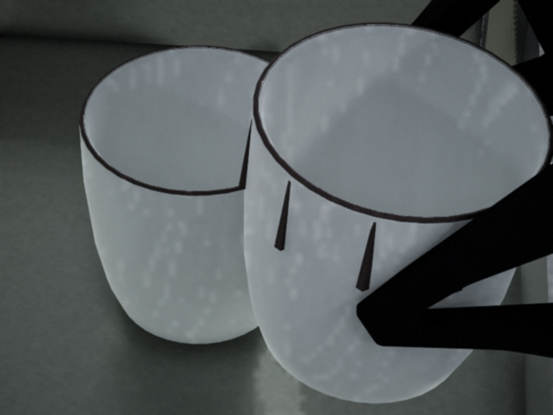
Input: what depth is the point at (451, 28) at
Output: 0.529 metres
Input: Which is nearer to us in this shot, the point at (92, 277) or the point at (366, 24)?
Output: the point at (366, 24)
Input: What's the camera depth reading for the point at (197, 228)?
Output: 0.623 metres
